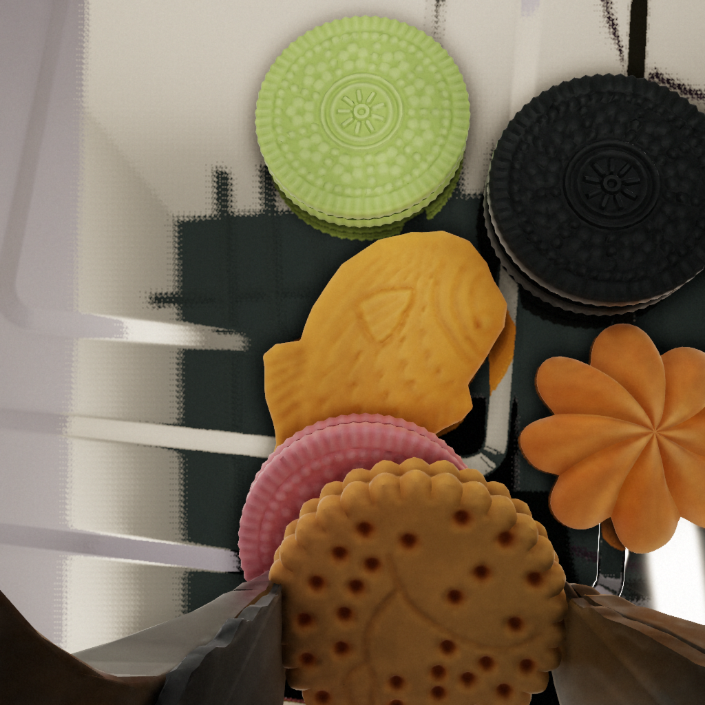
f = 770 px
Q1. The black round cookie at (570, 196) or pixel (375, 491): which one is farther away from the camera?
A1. the black round cookie at (570, 196)

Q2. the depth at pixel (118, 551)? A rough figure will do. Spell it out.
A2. fifteen centimetres

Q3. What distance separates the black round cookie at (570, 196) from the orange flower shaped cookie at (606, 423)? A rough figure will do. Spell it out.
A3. four centimetres

